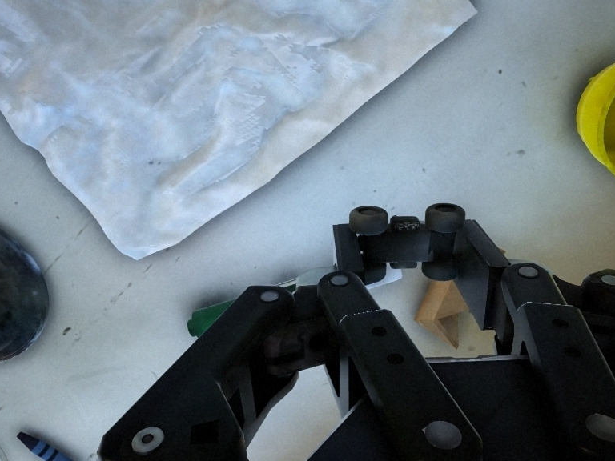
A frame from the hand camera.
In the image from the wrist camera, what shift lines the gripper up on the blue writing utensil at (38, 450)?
left 203 mm, down 173 mm
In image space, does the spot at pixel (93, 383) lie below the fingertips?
yes
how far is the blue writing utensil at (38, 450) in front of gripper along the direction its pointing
approx. 69 mm
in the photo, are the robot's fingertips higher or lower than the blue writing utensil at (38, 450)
higher
